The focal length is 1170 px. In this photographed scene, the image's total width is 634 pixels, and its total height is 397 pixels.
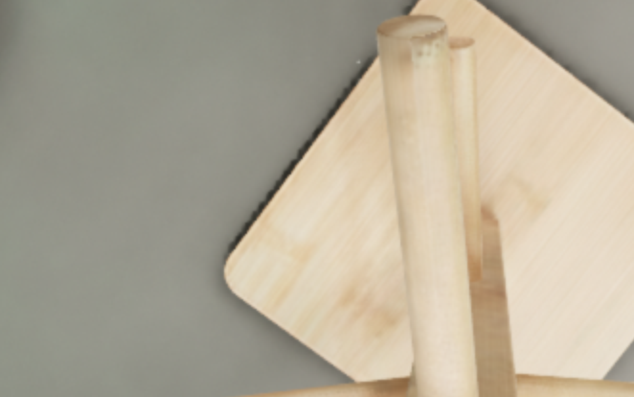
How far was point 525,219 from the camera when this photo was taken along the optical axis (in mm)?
486

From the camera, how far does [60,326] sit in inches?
20.61

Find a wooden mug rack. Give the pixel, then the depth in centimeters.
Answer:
[500,223], 48.8 centimeters

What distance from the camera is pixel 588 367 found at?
0.491 m

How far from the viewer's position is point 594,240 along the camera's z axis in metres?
0.484

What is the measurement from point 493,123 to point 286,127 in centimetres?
8.7

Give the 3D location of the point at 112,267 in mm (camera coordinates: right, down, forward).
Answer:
(-87, 30, 518)

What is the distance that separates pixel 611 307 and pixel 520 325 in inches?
1.57

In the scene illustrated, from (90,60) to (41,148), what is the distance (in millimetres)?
43

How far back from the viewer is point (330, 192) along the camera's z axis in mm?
494

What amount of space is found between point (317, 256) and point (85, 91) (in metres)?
0.119

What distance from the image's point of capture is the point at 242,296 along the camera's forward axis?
19.83 inches

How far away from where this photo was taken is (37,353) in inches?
20.71

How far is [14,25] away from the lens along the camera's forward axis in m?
0.509

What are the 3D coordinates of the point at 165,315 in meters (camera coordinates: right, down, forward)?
(-0.065, 0.051, 0.518)
